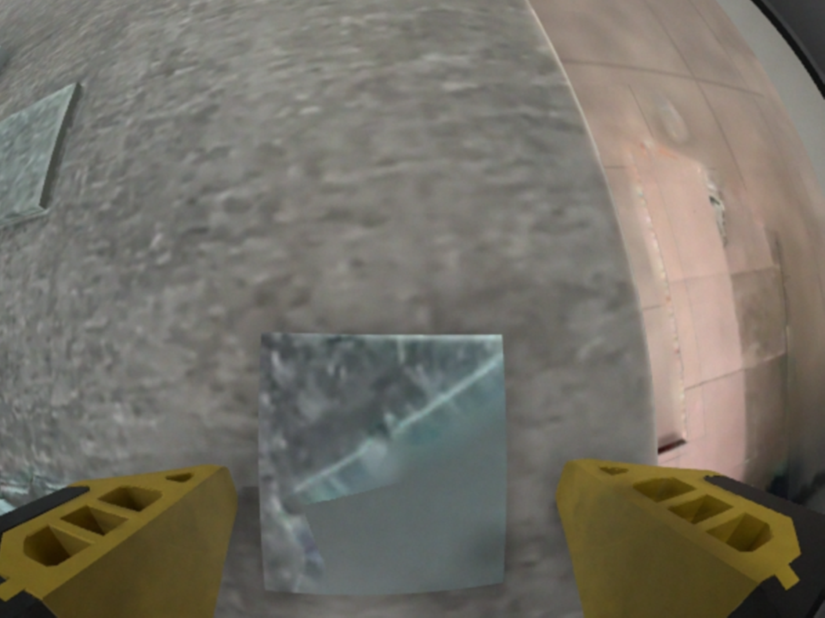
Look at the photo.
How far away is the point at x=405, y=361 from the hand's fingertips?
~32 millimeters
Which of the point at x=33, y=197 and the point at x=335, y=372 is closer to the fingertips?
the point at x=335, y=372
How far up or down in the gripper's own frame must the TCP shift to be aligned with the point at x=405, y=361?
up 26 millimeters
